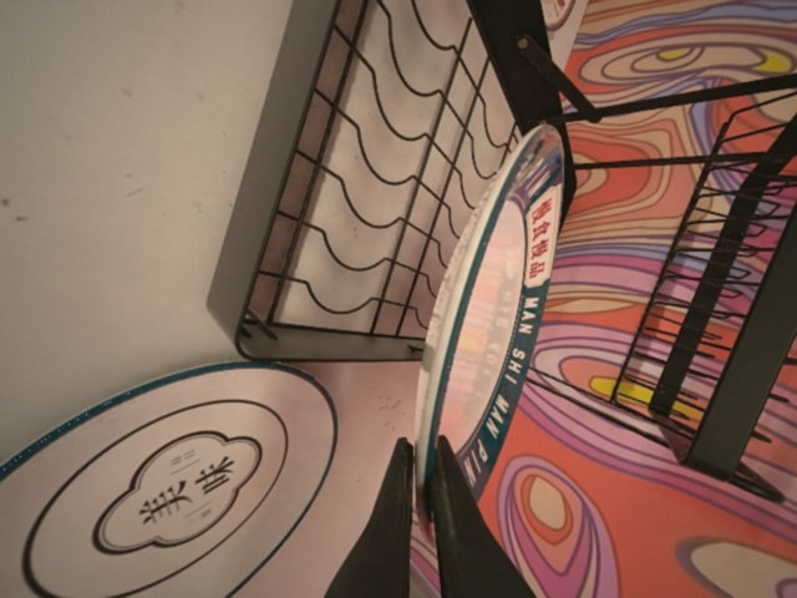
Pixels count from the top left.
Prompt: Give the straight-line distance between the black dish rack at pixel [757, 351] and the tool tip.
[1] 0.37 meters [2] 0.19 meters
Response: [2] 0.19 meters

